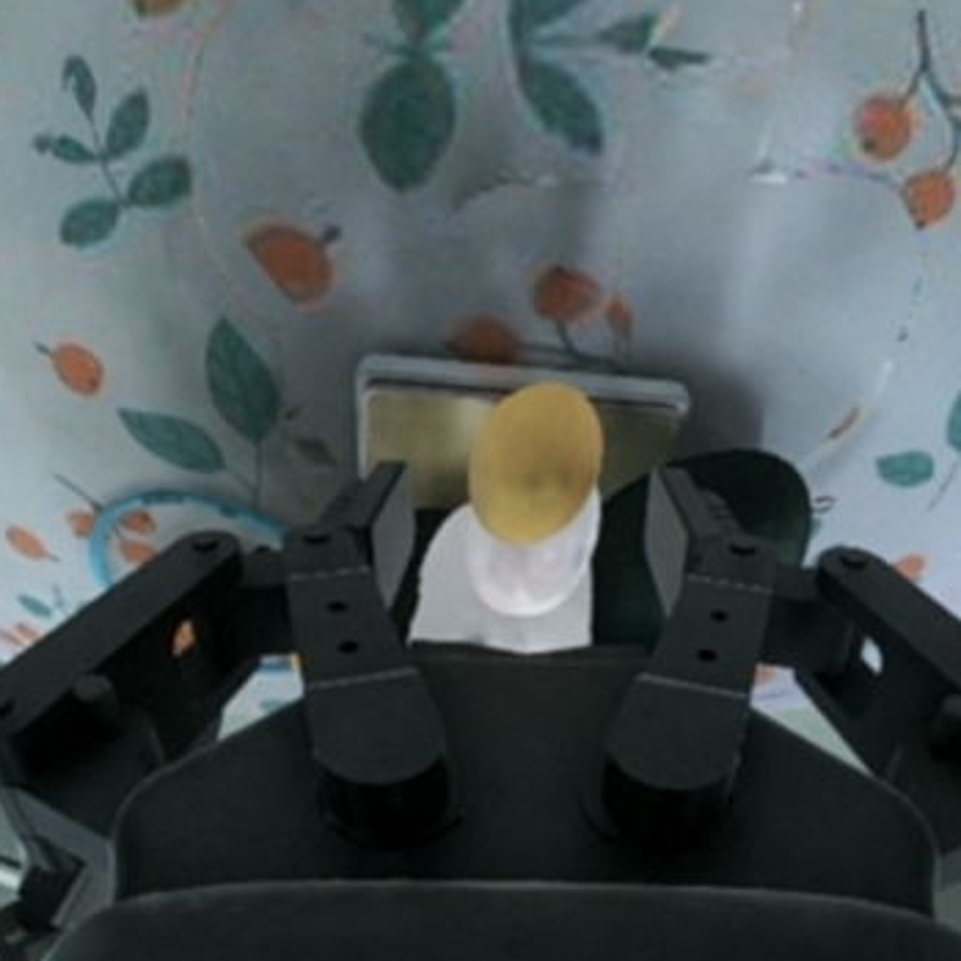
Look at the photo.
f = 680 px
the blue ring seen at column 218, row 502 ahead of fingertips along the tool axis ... 8.5 cm
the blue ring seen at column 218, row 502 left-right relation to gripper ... left
